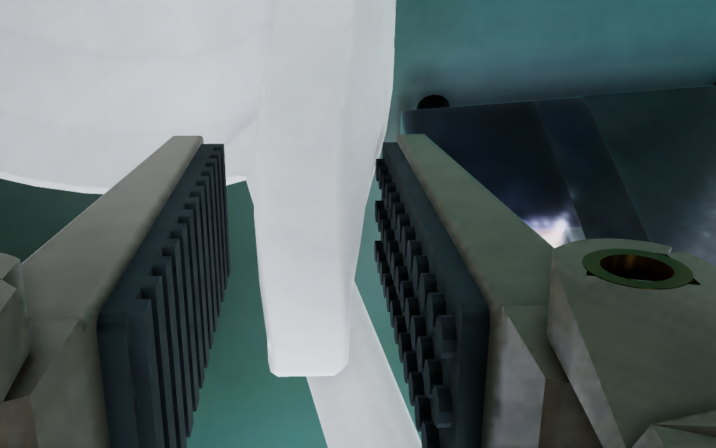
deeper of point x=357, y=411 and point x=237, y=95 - Point x=237, y=95
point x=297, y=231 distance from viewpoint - 2.9 inches
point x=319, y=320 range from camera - 3.1 inches
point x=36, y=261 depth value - 2.2 inches
